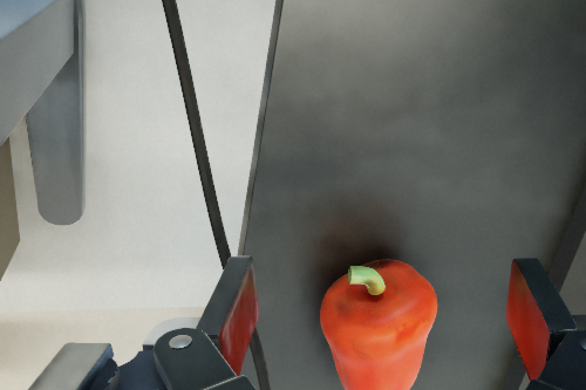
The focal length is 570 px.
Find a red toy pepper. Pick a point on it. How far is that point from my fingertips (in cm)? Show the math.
Where the fingertips would meet: at (383, 274), depth ≈ 17.8 cm
Red toy pepper: at (388, 356), depth ≈ 23.4 cm
Ahead = object depth - fingertip depth = 23.4 - 17.8 = 5.6 cm
Right of the fingertips ≈ 0.3 cm
Down from the fingertips ≈ 4.0 cm
Total distance = sqrt(ahead^2 + right^2 + down^2) = sqrt(5.6^2 + 0.3^2 + 4.0^2) = 6.9 cm
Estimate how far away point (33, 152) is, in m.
0.835
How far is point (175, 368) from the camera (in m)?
0.115
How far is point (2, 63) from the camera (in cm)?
45.6
